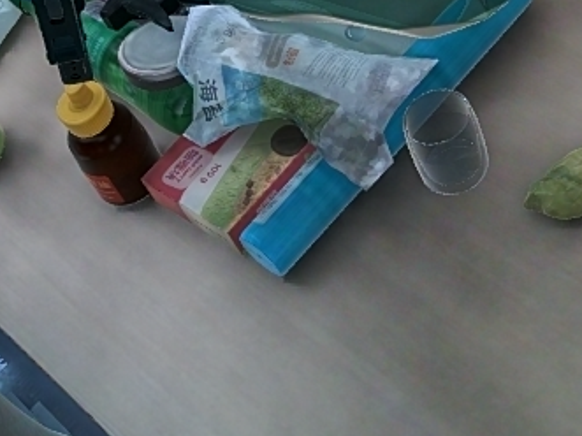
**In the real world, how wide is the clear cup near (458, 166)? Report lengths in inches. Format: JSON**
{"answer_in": 2.0}

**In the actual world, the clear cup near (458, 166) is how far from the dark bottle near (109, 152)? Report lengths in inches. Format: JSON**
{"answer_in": 10.4}

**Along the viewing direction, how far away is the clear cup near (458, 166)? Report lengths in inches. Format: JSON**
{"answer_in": 44.9}

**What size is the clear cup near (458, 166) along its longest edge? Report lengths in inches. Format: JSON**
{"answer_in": 3.0}

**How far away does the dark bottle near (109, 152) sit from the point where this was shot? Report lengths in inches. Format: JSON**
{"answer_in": 48.8}

